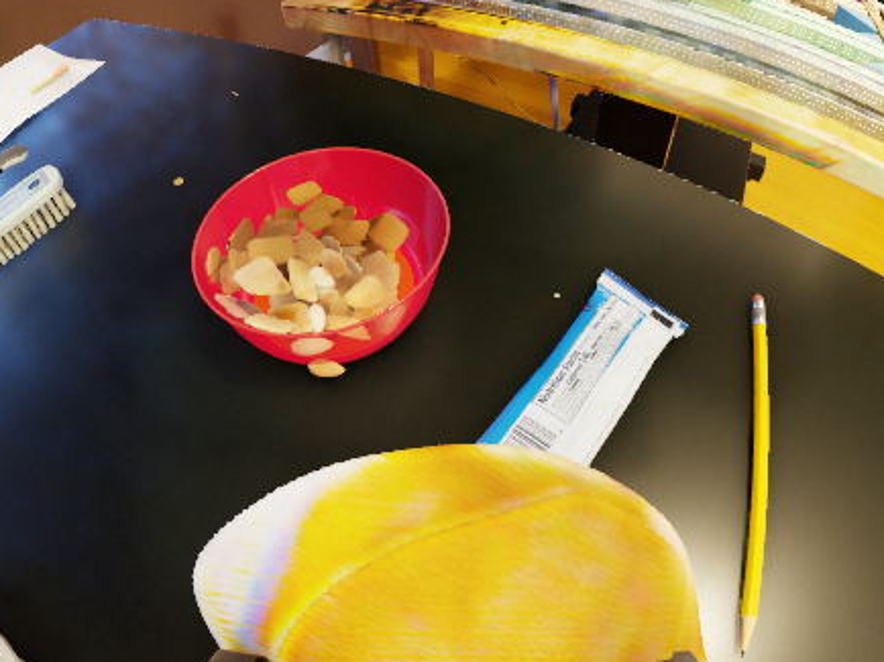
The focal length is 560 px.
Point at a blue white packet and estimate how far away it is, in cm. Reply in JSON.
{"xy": [571, 404], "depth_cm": 22.7}
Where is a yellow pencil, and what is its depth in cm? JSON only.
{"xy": [758, 465], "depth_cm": 21.8}
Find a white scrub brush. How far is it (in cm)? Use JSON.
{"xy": [15, 212], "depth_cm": 28.0}
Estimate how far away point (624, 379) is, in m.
0.234
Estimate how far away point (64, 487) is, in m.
0.208
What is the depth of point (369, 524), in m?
0.061
